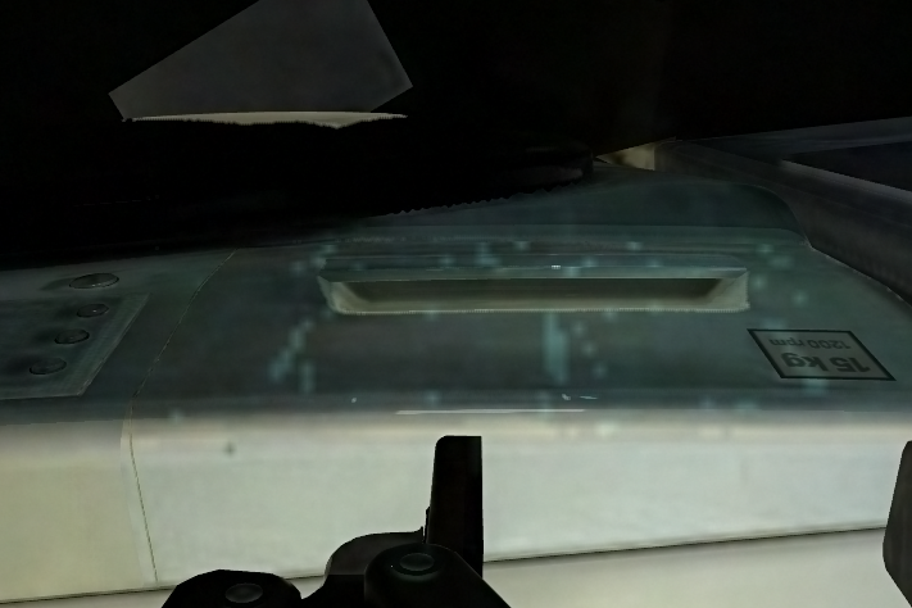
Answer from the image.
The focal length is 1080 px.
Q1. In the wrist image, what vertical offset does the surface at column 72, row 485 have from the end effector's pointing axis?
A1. Go 0.038 m down.

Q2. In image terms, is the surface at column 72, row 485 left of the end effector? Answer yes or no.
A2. yes

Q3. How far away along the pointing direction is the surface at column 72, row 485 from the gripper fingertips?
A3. I'd say 0.076 m.

